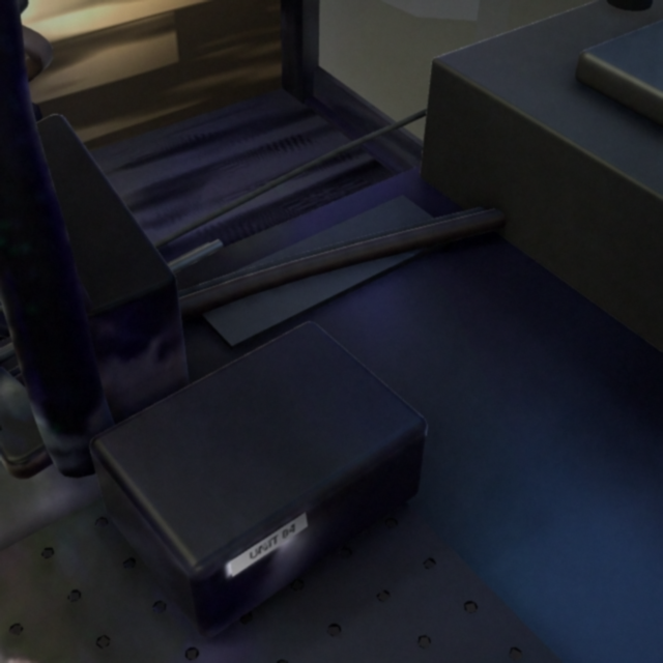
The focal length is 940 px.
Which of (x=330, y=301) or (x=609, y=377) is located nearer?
(x=609, y=377)

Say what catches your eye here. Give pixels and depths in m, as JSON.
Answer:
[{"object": "small dark box", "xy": [197, 484], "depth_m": 0.362}]

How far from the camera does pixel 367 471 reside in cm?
37.5

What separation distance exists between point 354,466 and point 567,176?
0.243 m

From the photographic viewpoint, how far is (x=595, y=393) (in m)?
0.499

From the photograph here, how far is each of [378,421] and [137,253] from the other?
0.142 m

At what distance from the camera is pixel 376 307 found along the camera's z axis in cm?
54.5

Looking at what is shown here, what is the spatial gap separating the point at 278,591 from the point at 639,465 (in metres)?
0.196

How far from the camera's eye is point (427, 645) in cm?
37.2

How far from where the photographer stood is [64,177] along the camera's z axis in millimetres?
482

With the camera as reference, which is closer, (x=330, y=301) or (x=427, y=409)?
(x=427, y=409)

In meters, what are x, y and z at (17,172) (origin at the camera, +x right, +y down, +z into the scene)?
(-0.103, -0.052, 0.308)

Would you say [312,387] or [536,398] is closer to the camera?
[312,387]

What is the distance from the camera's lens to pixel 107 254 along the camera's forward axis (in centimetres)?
43.7

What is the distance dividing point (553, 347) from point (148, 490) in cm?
25.9

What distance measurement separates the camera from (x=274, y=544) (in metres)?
0.357

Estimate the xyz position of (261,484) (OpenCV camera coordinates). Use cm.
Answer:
(-2.7, 5.9, 36.2)

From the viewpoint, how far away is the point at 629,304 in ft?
1.727
